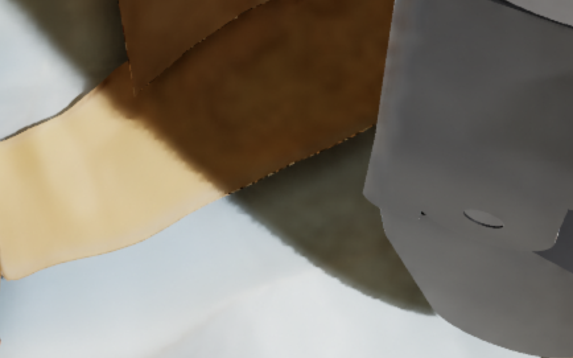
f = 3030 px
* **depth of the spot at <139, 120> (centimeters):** 52.8
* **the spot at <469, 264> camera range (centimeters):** 45.1
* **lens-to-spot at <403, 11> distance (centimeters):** 36.6
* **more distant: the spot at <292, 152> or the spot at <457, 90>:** spot at <292, 152>
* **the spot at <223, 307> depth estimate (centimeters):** 52.1
